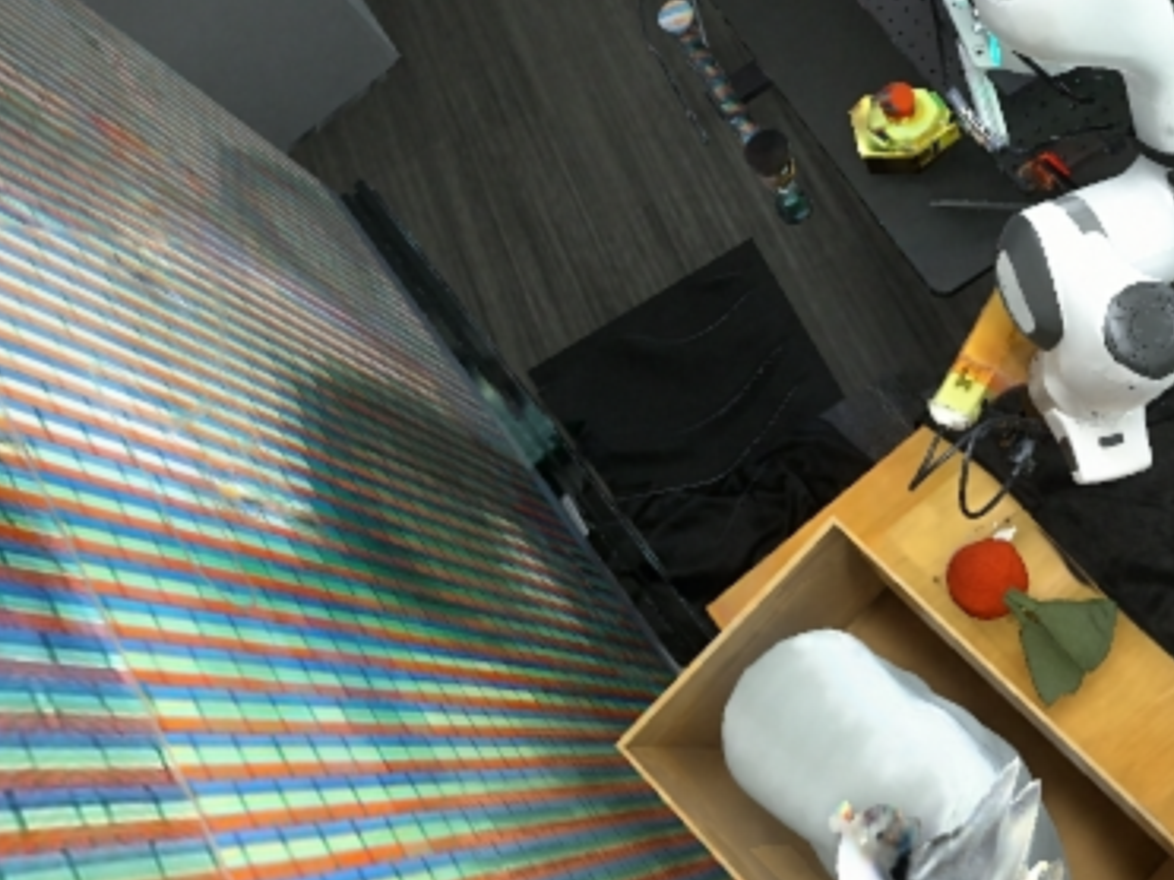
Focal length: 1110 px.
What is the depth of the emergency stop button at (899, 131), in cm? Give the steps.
Physical size ≈ 11.7 cm
Edges: (860, 151), (949, 107)
Size in pixels = √((949 - 860)² + (151 - 107)²) = 99 px
Distance from the camera = focal length × physical size / size in pixels = 1110 × 11.7 / 99 = 131.2 cm
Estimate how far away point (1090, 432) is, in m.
0.93
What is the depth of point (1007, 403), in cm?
126.2
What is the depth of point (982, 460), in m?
1.25
